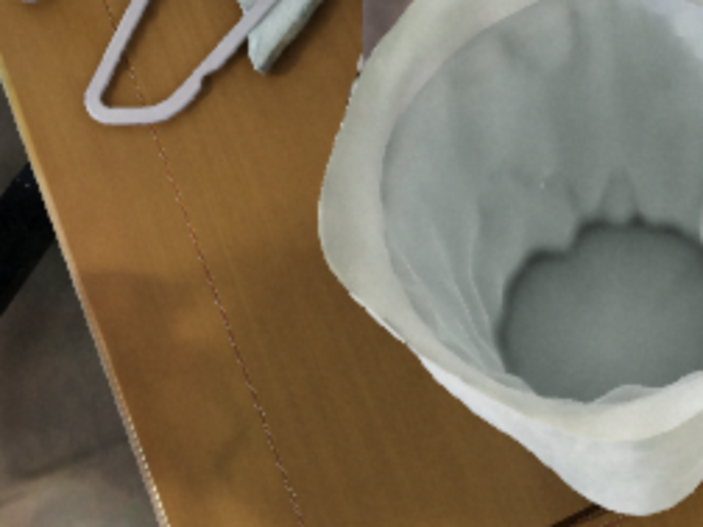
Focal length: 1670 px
what is distance of pixel (32, 472) to the camera
A. 2.016 metres B. 1.135 metres C. 3.582 metres
=> A. 2.016 metres
Judging by depth only, is the white bin at pixel (662, 129) nearer to the viewer than the white hanger at pixel (252, 20)?
A. No B. Yes
=> B. Yes
What depth does the camera see pixel (115, 157) at?
A. 1.141 metres B. 0.618 metres
=> A. 1.141 metres
is pixel (436, 355) more distant from the lens than pixel (193, 260)
A. No B. Yes
=> A. No
Compute the norm of the vector from pixel (115, 157) to the white bin at pixel (662, 129).
A. 0.241 metres B. 0.397 metres
=> B. 0.397 metres
Please tell me the depth of pixel (227, 71) as seen from the camera.
A. 1.144 metres B. 0.628 metres
=> A. 1.144 metres
